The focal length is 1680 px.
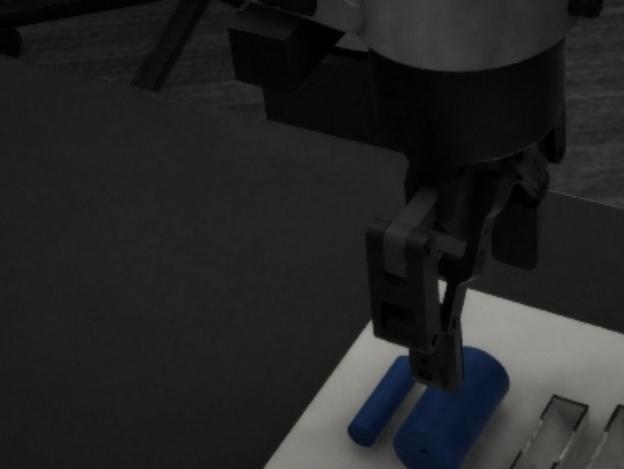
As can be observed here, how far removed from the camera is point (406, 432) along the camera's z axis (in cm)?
75.9

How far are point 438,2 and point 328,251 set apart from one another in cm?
34.9

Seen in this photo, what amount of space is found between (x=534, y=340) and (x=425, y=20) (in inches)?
11.45

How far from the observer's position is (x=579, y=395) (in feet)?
2.636

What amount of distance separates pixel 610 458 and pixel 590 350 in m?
0.078

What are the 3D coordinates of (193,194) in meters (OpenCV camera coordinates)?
(-0.068, -0.023, 0.961)

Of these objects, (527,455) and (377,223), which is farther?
(527,455)

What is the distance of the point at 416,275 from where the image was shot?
63.1 centimetres

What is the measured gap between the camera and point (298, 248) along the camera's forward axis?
3.006 feet

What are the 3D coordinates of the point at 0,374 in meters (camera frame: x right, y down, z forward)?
(-0.160, 0.072, 0.867)

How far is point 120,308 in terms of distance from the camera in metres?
0.895

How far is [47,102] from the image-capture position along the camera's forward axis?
104.4 centimetres

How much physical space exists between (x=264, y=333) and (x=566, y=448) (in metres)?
0.180

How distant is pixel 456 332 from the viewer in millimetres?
682

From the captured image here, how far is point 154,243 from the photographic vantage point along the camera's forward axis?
932 mm

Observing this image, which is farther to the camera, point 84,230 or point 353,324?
point 84,230

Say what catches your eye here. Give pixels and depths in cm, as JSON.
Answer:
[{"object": "blue rod", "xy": [374, 416], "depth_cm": 78.8}, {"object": "thick blue cylinder", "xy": [450, 419], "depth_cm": 75.9}]
